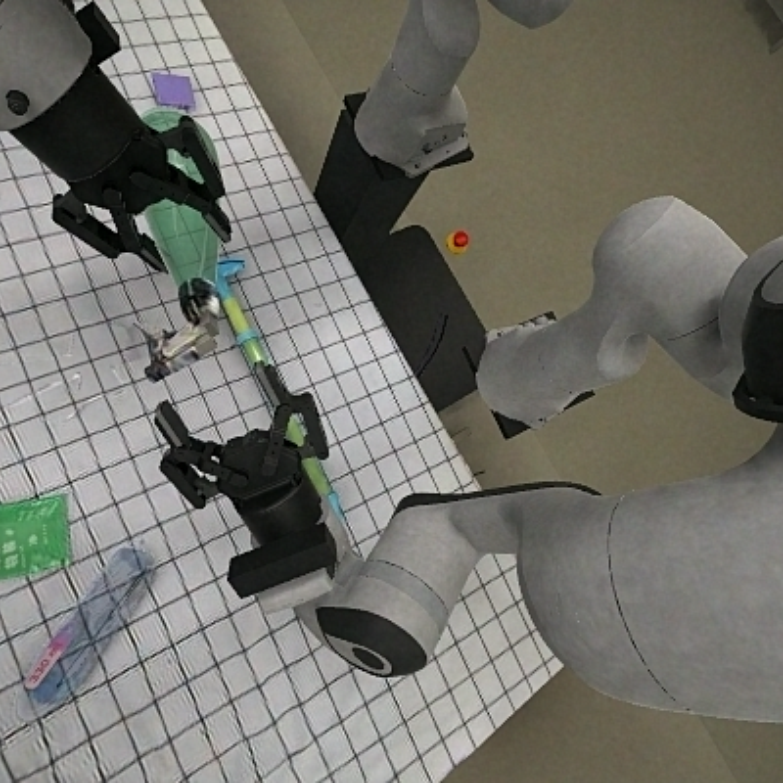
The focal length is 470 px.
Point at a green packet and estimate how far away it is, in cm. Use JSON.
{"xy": [0, 547], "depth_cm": 56.2}
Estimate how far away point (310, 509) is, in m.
0.44
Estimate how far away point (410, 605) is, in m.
0.41
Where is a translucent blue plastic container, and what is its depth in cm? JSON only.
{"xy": [124, 584], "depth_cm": 57.9}
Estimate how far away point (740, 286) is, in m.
0.37
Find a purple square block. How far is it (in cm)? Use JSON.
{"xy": [177, 94], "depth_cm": 75.3}
